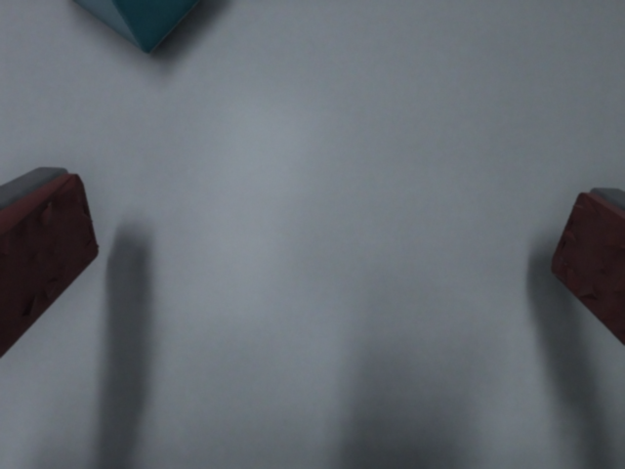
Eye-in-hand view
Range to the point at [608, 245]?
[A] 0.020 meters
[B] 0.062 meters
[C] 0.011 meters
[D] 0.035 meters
B
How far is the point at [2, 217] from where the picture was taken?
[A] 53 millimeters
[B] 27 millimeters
A
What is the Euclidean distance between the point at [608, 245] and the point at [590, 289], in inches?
0.3 inches.
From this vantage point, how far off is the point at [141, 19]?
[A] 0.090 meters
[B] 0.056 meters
A
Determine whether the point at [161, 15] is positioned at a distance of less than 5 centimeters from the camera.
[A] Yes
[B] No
B
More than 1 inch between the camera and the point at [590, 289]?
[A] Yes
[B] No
A
